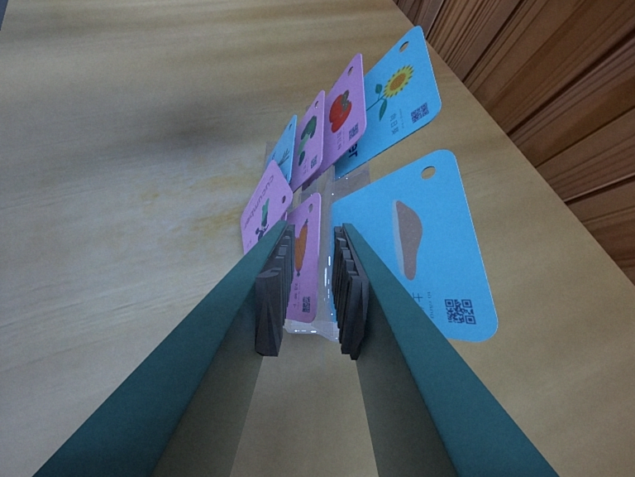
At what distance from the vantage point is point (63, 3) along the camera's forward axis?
323 mm

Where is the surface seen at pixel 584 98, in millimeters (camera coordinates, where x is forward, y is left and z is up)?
(219, -314, 165)

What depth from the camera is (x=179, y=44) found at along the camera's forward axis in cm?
30.9

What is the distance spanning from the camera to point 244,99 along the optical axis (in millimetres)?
278

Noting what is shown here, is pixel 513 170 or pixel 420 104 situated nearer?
pixel 420 104

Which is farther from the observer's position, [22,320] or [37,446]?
[22,320]

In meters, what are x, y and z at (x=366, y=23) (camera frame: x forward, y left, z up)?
(0.371, -0.099, 0.430)

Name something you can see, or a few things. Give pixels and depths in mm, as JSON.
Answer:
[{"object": "blue bamboo flash card", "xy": [283, 151], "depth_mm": 181}]

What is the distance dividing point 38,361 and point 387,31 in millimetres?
671

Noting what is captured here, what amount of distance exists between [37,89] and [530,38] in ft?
2.20

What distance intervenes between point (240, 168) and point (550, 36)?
41.8 cm

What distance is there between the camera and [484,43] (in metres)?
0.29

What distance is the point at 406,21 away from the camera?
0.38m

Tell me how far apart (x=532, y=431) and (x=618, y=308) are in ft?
0.60

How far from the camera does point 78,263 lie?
18.7cm

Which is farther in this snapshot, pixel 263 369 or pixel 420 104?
pixel 263 369

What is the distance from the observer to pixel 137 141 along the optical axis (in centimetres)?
24.0

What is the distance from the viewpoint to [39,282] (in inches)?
7.05
